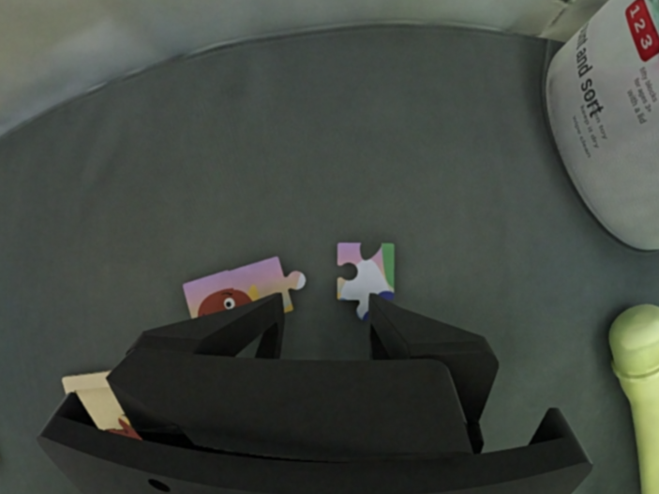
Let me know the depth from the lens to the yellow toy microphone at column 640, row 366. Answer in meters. 0.129 m.
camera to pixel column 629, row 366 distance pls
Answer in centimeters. 13.6 cm.
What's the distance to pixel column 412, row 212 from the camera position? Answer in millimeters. 179 mm.
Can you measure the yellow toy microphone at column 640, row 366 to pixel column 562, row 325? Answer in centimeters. 6.0 cm.
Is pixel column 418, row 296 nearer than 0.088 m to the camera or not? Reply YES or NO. NO.
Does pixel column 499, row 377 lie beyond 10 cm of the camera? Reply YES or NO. YES.
